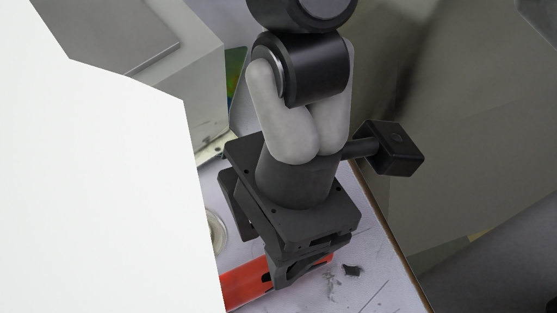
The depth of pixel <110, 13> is 1.42 m.
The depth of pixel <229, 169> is 1.38 m.
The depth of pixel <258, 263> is 1.41 m.
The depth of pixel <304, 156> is 1.29 m.
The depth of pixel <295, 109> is 1.28 m.
